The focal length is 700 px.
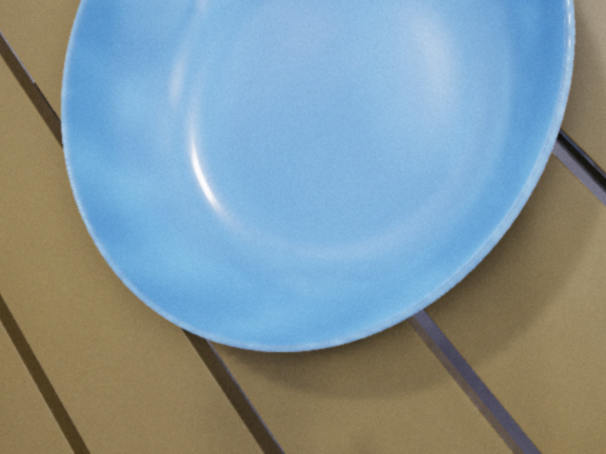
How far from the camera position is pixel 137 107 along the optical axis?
209 mm

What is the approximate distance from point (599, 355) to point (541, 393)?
1.6cm

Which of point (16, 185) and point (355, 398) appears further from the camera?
point (16, 185)

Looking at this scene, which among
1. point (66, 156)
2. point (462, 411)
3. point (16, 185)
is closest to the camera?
point (462, 411)

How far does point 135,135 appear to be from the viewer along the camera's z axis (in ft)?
0.680

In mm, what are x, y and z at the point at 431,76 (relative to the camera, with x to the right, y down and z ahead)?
(33, -39, 181)

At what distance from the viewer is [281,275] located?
190mm

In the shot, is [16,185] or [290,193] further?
[16,185]

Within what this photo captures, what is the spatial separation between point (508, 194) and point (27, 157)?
0.545 ft

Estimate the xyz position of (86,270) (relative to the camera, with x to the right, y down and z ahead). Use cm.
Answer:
(-6.9, 1.4, 22.8)

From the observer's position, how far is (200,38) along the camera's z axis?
8.33 inches

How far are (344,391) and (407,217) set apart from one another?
0.161ft

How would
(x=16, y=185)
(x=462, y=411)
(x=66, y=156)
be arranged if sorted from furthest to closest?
(x=16, y=185) > (x=66, y=156) > (x=462, y=411)

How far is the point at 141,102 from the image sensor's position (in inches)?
8.24

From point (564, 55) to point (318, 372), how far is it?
102 mm

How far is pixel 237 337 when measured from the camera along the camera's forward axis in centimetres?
16.7

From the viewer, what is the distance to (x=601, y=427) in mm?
157

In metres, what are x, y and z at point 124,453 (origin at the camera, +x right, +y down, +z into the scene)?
(-0.053, 0.068, 0.214)

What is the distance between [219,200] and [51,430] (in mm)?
94

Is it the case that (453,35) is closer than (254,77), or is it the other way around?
(453,35)

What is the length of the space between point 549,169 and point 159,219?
106 mm

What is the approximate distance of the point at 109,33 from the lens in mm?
203

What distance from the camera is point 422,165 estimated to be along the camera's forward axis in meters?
0.179
